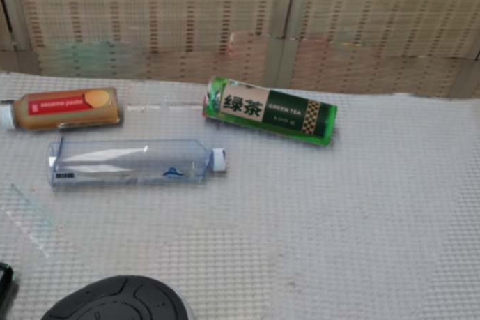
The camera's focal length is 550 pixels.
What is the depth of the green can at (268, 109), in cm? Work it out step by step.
Physical size ≈ 19.0 cm
Edges: (209, 95), (333, 126)
Size in pixels = √((333 − 209)² + (126 − 95)²) = 128 px
Distance = focal length × physical size ÷ size in pixels = 550 × 19.0 ÷ 128 = 81.6 cm
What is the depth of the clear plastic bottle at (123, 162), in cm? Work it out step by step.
Physical size ≈ 21.4 cm
Edges: (46, 164), (213, 161)
Size in pixels = √((213 − 46)² + (164 − 161)²) = 167 px
Distance = focal length × physical size ÷ size in pixels = 550 × 21.4 ÷ 167 = 70.5 cm
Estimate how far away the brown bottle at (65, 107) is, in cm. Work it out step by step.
Physical size ≈ 5.3 cm
Edges: (64, 90), (67, 127)
Size in pixels = √((67 − 64)² + (127 − 90)²) = 37 px
Distance = focal length × physical size ÷ size in pixels = 550 × 5.3 ÷ 37 = 78.8 cm
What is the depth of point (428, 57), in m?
1.214
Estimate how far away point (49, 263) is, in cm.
66.5
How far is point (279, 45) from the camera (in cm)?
108.2
